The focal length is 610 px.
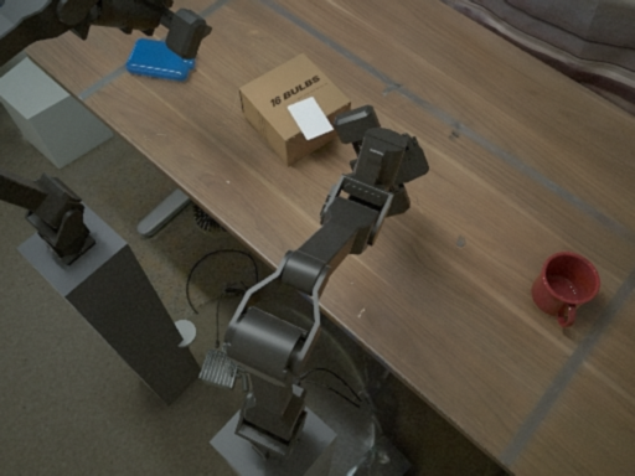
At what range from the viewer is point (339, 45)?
51.96 inches

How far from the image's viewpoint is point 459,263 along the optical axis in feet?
3.532

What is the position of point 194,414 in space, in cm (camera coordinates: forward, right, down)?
(179.8, -36.6, 52.5)

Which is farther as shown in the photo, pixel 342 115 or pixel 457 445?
pixel 457 445

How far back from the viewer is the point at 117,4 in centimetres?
80.8

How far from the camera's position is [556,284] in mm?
1056

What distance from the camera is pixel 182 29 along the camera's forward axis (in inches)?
33.74

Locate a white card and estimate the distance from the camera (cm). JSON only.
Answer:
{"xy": [311, 118], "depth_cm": 111.3}

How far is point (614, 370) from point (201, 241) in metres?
1.409

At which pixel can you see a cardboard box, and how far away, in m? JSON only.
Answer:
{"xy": [267, 115], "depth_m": 1.117}

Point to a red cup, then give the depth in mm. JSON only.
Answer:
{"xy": [566, 273], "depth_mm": 1047}

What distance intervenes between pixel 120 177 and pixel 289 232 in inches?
50.57

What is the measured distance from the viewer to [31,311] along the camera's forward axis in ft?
6.377

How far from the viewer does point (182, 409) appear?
1804 mm

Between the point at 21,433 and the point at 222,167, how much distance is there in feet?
3.774

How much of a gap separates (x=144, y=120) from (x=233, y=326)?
74.0 cm

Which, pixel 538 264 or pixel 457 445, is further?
pixel 457 445

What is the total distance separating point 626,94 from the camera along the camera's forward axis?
48.82 inches

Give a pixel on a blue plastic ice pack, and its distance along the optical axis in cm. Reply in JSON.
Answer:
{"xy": [158, 57], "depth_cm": 126.3}

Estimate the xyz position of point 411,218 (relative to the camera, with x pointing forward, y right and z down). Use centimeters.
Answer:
(111.8, 17.3, -3.6)

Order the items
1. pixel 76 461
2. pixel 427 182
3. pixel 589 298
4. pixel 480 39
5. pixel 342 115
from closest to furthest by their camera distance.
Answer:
1. pixel 342 115
2. pixel 589 298
3. pixel 427 182
4. pixel 480 39
5. pixel 76 461
